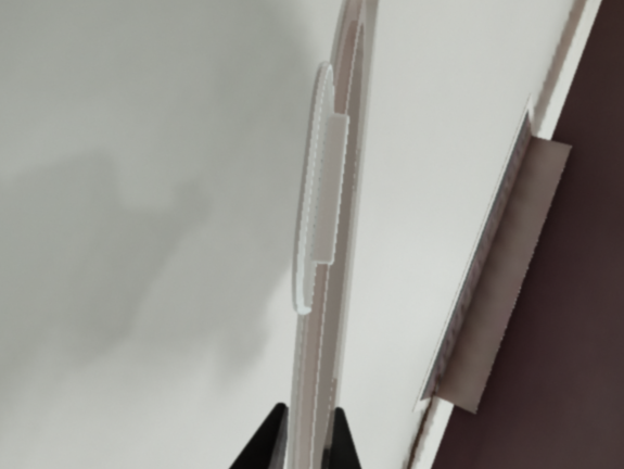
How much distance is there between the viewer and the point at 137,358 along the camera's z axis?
0.181 metres

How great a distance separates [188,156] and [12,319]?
69mm

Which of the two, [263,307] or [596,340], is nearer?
[263,307]

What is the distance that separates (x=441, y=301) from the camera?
1.782 feet

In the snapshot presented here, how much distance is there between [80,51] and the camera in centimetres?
13.1

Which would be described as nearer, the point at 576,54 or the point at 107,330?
the point at 107,330

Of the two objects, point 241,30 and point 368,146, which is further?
point 368,146

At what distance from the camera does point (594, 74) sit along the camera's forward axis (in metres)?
0.717

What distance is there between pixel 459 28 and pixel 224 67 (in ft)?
0.757

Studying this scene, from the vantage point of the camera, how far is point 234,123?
0.186 meters

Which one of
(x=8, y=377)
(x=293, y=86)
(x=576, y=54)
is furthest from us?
(x=576, y=54)

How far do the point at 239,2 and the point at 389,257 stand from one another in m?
0.230

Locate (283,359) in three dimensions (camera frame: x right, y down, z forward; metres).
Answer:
(-0.015, 0.066, 0.275)

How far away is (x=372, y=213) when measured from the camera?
0.316 metres

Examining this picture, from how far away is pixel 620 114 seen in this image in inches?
27.19

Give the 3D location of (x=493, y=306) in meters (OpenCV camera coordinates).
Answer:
(0.240, 0.095, 0.673)

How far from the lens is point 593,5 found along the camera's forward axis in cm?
82.3

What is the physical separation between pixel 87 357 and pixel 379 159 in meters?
0.193

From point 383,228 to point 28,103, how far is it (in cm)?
24.4

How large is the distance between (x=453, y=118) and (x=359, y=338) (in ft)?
0.592

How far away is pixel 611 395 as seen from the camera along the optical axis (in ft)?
2.053

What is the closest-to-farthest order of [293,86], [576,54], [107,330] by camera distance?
[107,330] < [293,86] < [576,54]

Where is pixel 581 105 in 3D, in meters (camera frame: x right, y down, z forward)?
(0.383, -0.183, 0.715)
